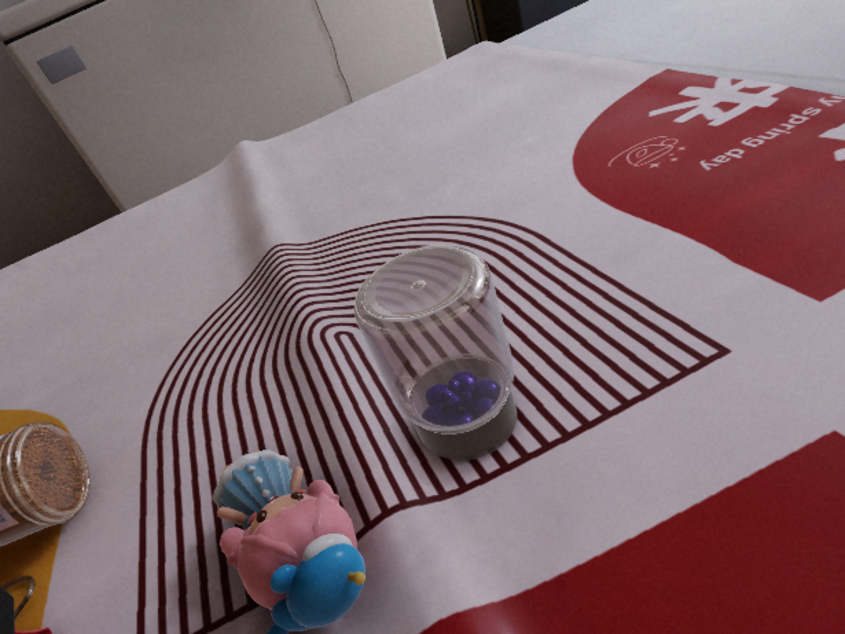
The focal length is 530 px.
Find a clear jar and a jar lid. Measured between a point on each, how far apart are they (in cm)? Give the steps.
Clear jar: at (438, 330), depth: about 13.9 cm
Jar lid: at (467, 444), depth: about 17.2 cm
Difference in the image plane: about 3.9 cm
Depth difference = 17.2 - 13.9 = 3.3 cm
Distance = sqrt(difference in the image plane^2 + depth difference^2) = sqrt(3.9^2 + 3.3^2) = 5.1 cm
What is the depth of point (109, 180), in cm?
186.1
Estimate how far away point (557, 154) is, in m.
0.319
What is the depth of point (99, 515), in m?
0.220
